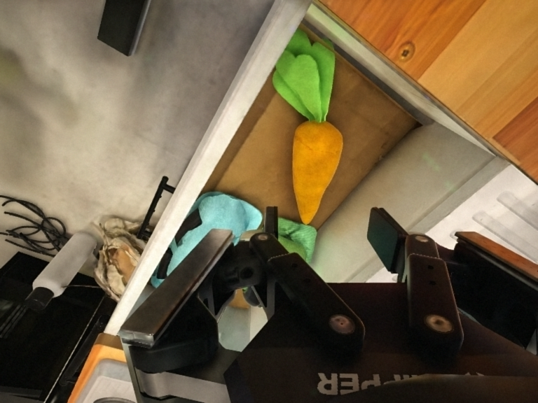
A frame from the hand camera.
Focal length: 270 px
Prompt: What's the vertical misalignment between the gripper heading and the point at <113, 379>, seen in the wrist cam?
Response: down 19.2cm

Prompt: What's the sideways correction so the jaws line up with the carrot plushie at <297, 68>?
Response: left 1.4cm

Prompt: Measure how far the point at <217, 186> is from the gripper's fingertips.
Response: 12.3cm

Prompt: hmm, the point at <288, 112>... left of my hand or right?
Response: left

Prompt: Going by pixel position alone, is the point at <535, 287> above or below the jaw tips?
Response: below

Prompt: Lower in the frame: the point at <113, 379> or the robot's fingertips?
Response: the point at <113, 379>

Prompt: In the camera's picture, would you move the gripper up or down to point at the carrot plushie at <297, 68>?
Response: up

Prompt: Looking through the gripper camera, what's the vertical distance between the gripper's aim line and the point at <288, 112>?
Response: up 5.7cm

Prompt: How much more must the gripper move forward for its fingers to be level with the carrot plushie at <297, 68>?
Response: 6.2cm

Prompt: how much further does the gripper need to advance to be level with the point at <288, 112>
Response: 8.0cm

